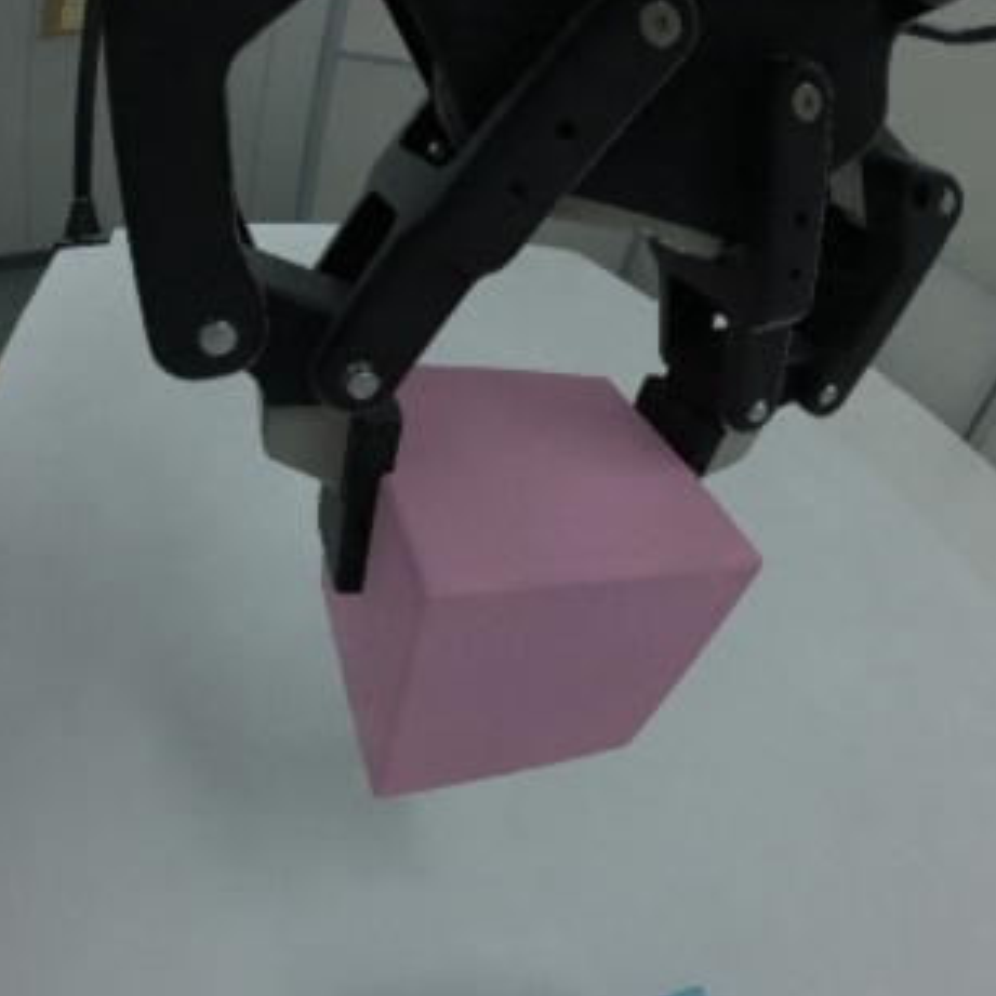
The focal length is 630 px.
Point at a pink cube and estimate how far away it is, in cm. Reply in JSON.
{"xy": [533, 634], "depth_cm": 8.9}
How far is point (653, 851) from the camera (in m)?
0.217
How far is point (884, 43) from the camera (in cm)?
5.3
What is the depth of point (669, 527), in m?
0.096
